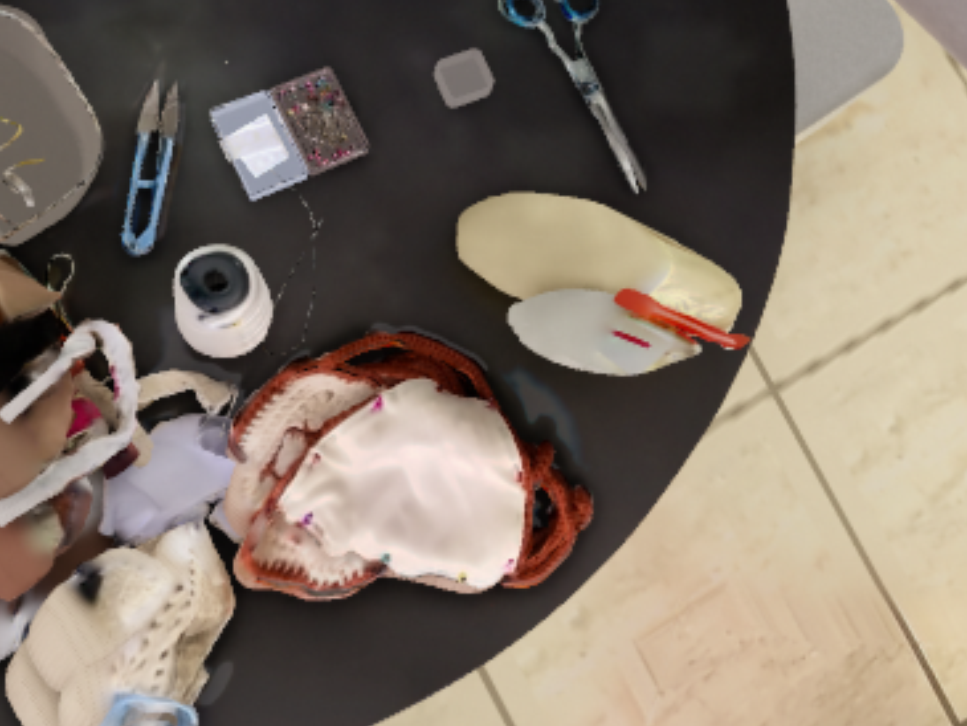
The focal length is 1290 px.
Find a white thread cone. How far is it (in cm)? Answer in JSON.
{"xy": [239, 313], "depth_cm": 63.8}
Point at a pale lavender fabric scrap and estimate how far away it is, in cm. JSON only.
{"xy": [184, 486], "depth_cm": 69.6}
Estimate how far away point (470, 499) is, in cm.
72.4
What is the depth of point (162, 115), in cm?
74.2
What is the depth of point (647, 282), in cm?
74.0
